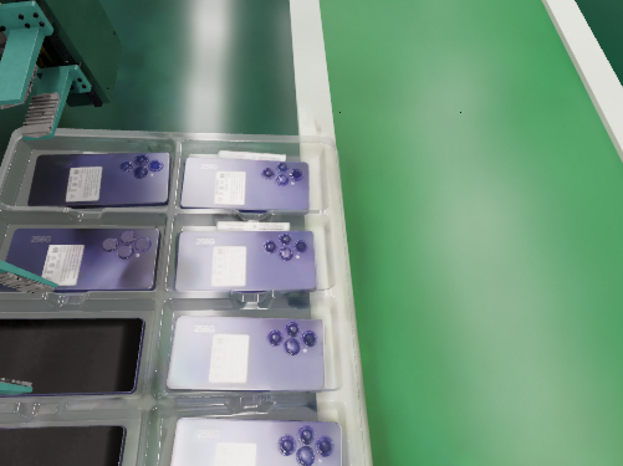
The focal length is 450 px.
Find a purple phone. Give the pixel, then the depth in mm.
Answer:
(209,254), 533 mm

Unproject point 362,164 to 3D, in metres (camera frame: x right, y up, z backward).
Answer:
(0.074, 0.099, -0.651)

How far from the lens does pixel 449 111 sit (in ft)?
2.37

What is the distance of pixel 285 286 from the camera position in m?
0.52

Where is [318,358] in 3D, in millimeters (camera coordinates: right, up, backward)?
(8, -136, -488)

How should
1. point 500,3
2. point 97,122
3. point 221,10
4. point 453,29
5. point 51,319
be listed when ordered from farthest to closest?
1. point 500,3
2. point 453,29
3. point 221,10
4. point 97,122
5. point 51,319

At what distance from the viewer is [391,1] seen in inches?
33.35

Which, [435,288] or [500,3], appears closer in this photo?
[435,288]

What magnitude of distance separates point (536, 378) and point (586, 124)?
0.45 m

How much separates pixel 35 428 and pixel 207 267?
223mm

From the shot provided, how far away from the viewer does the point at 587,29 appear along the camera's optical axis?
85.5cm

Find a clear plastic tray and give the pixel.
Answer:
(151, 430)

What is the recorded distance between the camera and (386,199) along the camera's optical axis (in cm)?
62.6

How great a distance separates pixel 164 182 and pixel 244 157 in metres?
0.11

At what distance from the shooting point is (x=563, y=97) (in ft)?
2.52

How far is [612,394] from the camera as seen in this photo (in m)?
0.53

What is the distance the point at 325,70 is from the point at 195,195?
0.31 metres

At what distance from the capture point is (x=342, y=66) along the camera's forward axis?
74.7cm

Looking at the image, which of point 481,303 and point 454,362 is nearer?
point 454,362
